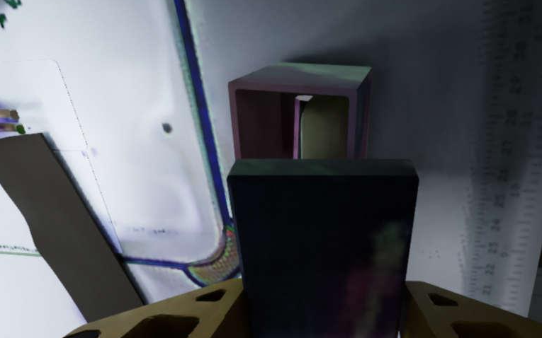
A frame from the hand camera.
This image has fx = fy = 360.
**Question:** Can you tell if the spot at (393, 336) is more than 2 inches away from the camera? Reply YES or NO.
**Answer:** YES.

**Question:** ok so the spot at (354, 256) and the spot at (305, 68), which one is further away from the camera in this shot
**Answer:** Farther: the spot at (305, 68)

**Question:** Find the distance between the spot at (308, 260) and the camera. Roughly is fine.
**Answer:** Close to 3 inches.

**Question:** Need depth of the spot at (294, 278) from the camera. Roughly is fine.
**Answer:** Its depth is about 3 inches.

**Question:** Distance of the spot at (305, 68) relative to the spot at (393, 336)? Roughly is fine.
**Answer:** Just about 3 inches.

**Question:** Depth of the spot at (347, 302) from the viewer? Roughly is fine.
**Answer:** Looks like 3 inches.

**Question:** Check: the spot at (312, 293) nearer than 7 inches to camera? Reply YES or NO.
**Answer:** YES.

